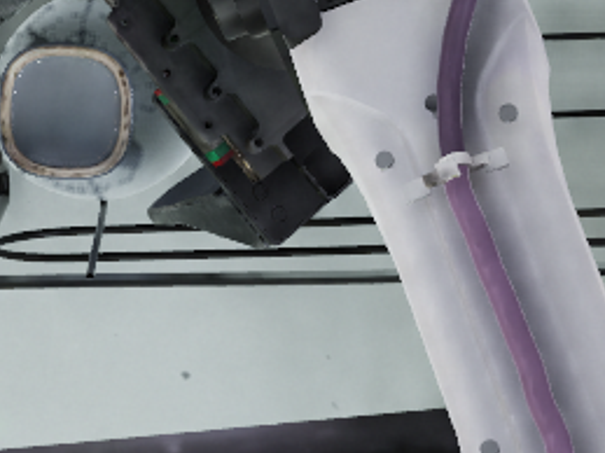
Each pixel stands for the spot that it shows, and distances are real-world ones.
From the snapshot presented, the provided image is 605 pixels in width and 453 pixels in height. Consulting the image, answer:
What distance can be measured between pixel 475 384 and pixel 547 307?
2.7 cm

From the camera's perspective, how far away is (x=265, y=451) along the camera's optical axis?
1.585 m

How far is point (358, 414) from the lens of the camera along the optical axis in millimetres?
1565

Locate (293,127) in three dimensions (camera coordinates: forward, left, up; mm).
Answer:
(1396, 3, 30)

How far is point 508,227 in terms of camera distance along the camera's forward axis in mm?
1161

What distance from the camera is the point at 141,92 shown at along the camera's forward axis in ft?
4.722

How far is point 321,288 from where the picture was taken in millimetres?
1560

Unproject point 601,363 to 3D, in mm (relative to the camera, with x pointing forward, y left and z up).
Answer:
(1143, -75, -34)

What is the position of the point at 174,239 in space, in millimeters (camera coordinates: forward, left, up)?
(1559, 44, -4)

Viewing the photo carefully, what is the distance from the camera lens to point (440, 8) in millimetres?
1190

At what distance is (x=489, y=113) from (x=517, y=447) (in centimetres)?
9.3

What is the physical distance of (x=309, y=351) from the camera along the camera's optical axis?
1.563 m

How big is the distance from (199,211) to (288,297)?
143mm

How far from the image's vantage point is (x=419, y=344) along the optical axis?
5.125 ft

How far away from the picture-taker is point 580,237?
1.164m

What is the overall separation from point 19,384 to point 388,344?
127 millimetres

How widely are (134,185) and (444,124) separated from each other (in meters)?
0.321

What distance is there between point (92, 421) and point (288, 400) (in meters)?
0.067
